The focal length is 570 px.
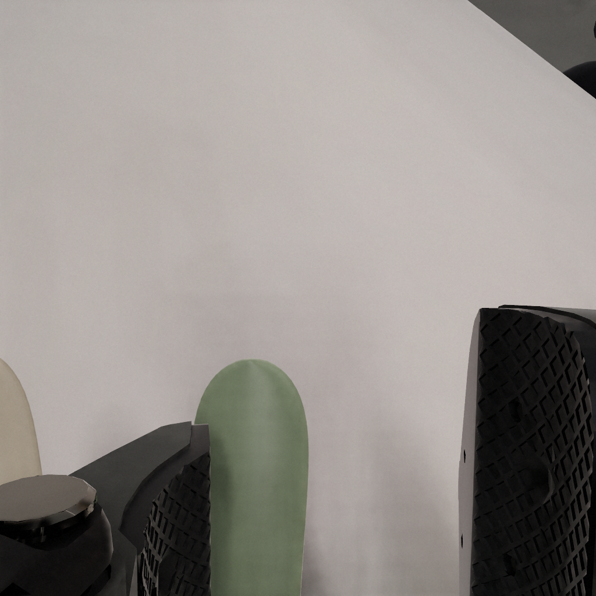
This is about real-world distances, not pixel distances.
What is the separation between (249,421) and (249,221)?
143 millimetres

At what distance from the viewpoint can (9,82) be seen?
0.894 feet

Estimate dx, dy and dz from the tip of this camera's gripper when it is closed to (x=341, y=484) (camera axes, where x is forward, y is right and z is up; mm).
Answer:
(84, 8, -31)

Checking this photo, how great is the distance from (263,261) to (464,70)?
0.141 meters

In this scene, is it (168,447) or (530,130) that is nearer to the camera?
(168,447)

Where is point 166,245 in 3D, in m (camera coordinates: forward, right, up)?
(0.222, -0.051, 0.020)

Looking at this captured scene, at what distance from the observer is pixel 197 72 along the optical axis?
0.894 feet

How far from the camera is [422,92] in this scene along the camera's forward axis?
0.262 m

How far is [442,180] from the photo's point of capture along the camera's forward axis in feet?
0.771

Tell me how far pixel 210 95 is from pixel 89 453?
0.551 ft

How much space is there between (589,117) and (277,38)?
0.497 ft

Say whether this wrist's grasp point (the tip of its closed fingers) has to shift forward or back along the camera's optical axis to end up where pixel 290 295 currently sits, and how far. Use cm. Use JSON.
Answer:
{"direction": "forward", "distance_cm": 11.8}

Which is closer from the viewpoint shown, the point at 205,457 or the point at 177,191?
the point at 205,457

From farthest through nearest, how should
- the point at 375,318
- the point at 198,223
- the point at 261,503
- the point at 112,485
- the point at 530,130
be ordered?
the point at 530,130, the point at 198,223, the point at 375,318, the point at 261,503, the point at 112,485

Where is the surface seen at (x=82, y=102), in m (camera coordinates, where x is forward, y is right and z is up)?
(0.264, -0.100, 0.091)

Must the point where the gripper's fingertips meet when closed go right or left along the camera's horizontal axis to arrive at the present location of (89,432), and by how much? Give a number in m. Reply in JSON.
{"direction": "left", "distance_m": 0.074}

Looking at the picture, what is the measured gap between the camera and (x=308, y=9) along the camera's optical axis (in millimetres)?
295

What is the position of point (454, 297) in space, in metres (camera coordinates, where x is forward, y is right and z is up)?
(0.207, 0.057, 0.000)

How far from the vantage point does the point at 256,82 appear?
10.54 inches

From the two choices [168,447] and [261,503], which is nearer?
[168,447]

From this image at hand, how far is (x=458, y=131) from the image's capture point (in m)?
0.249

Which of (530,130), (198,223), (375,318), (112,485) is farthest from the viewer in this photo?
(530,130)

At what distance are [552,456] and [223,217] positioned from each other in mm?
186

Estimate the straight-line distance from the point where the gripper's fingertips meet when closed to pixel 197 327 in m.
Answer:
0.121

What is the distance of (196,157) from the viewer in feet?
0.804

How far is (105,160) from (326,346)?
0.129 meters

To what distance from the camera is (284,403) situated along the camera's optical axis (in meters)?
0.095
